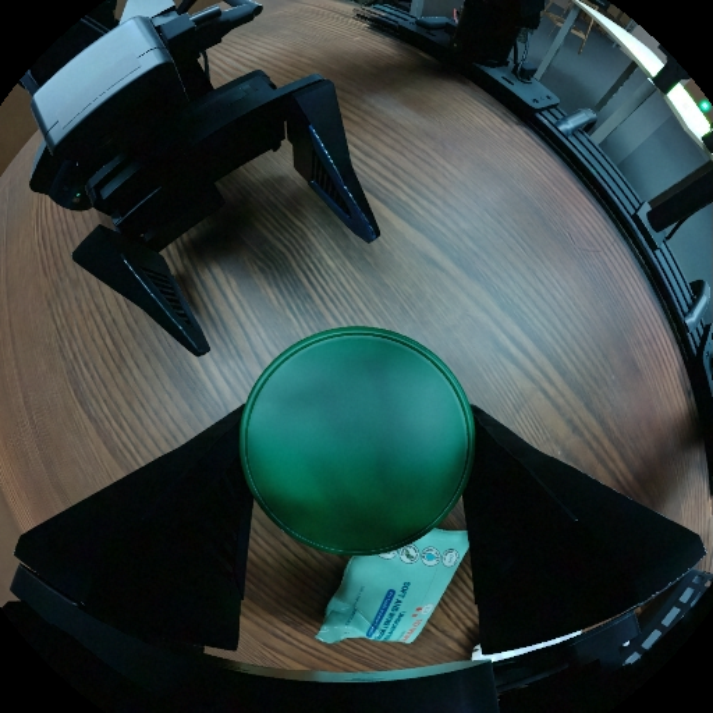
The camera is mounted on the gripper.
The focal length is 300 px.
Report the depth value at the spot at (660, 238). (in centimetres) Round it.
17 cm
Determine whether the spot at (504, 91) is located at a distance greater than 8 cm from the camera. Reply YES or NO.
YES
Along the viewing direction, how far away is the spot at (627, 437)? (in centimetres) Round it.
18 cm
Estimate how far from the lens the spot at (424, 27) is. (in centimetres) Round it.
18 cm
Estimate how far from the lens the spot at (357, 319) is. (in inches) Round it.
7 in
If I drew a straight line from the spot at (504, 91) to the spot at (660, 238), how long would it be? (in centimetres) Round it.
21 cm
